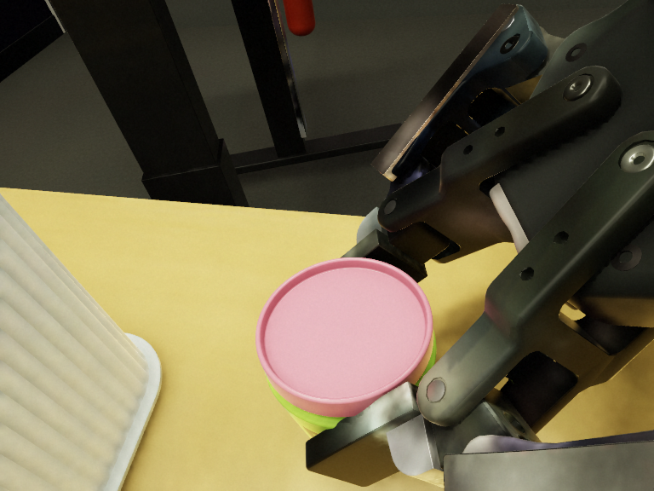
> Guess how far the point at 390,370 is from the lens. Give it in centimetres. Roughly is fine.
13 cm
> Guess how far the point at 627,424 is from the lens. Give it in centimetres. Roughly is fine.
17 cm
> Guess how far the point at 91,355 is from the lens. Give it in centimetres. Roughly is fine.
17 cm
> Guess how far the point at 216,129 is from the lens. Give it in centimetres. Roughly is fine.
179 cm
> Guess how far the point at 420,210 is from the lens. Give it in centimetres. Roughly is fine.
14 cm
